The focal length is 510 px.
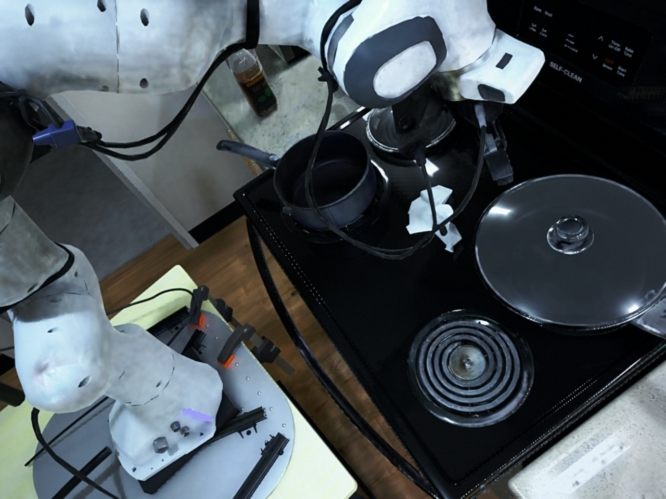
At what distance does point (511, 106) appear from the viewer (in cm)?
102.9

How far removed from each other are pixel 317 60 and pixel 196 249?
1233mm

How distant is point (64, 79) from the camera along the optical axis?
42.2cm

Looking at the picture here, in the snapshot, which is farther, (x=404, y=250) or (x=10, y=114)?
(x=404, y=250)

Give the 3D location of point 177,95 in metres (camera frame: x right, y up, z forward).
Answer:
(-0.565, 0.559, 1.861)

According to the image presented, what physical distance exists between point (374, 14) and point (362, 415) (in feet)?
4.767

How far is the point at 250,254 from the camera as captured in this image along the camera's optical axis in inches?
88.43

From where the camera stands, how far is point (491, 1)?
902 mm

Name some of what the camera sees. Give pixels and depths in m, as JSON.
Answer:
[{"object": "curved black strip", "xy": [415, 475], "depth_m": 0.776}, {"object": "tea bottle", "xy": [257, 101], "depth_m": 1.297}]

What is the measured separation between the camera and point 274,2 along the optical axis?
0.550 metres

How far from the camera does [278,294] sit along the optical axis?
3.412 feet

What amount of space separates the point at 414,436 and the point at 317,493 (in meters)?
0.203

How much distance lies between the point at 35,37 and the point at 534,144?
2.772ft

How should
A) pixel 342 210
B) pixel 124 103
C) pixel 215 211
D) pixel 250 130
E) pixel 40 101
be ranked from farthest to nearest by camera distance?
pixel 215 211 > pixel 124 103 > pixel 250 130 > pixel 342 210 > pixel 40 101

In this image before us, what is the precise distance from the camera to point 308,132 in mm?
1257

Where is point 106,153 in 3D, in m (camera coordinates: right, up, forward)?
(-0.206, 0.088, 0.466)

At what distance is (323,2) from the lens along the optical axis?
1.858 feet

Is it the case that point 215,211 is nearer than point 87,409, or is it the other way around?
point 87,409
